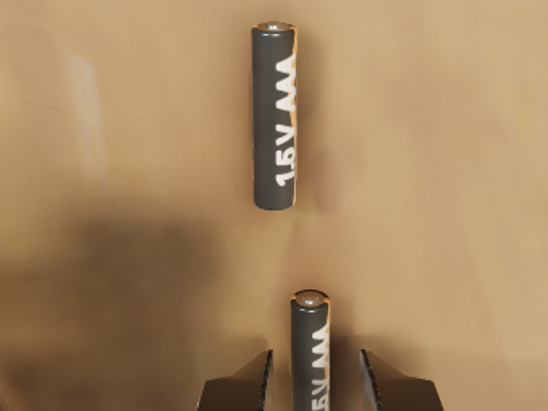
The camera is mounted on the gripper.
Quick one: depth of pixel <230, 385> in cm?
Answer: The camera is 17.0 centimetres from pixel <230, 385>.
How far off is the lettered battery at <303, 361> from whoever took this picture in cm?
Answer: Approximately 21.2 centimetres.
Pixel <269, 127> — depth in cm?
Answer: Depth: 18.4 centimetres.
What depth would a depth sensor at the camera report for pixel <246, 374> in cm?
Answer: 17.9 centimetres or so.
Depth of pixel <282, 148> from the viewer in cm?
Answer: It's about 18.7 centimetres away.
